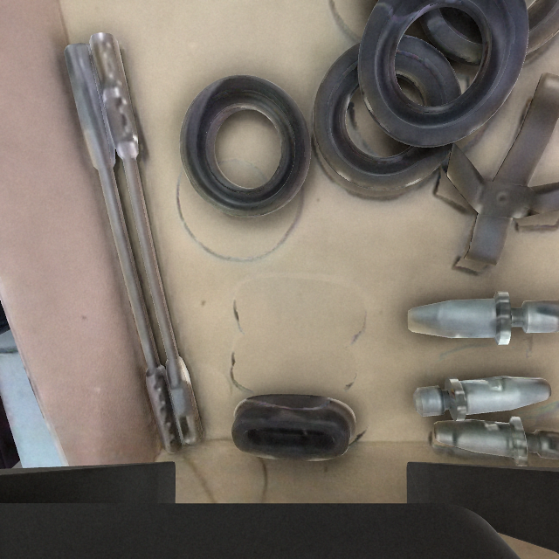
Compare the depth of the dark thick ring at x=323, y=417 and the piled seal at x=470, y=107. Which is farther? The dark thick ring.
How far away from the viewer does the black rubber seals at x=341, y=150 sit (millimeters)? ~131mm.
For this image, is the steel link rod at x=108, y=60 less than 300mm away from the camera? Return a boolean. True
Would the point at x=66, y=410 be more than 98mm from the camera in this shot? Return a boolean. True
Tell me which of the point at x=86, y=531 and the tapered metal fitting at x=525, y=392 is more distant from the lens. The tapered metal fitting at x=525, y=392.
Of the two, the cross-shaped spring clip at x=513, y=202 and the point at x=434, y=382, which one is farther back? The point at x=434, y=382.
